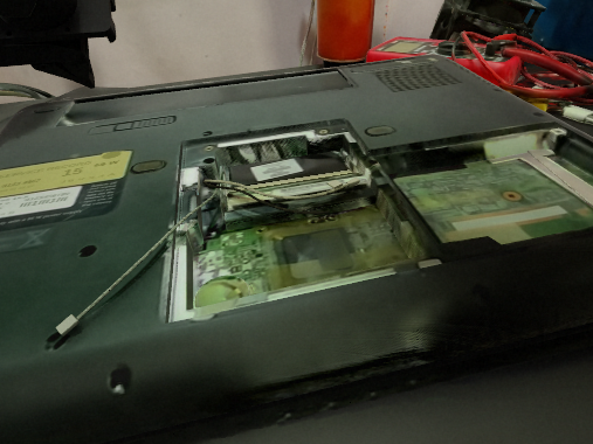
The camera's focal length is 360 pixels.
Input: I'm trying to figure out how much farther back the point at (36, 237) is than the point at (200, 332). Any idea? Answer in a sentence.
Output: The range offset of the point at (36, 237) beyond the point at (200, 332) is 38 millimeters.
Input: 300 millimeters — is the point at (147, 203) closer than that to the camera? Return a boolean.
Output: true
Input: Estimate the extra distance from the camera to the point at (9, 92) compared with the point at (275, 331). Answer in a sentence.
Output: The distance from the camera to the point at (9, 92) exceeds that to the point at (275, 331) by 304 millimeters.
Input: Which is at less depth: the point at (163, 252) or the point at (266, 96)? Answer in a sentence.
Output: Of the point at (163, 252) and the point at (266, 96), the camera is closer to the point at (163, 252).
Input: Roughly how far is the point at (266, 96) from the point at (275, 331) in the actual scene? Answer in a sentence.
Output: From the point at (266, 96) to the point at (275, 331) it is 191 millimeters.
Input: how far apart the point at (163, 252) and the point at (147, 203)
Answer in a sentence.
Output: A string stretched from the point at (163, 252) to the point at (147, 203) would measure 35 millimeters.
Input: The point at (36, 237) and the point at (200, 332): distance? Answer in a sentence.
Output: The distance from the point at (36, 237) to the point at (200, 332) is 90 millimeters.
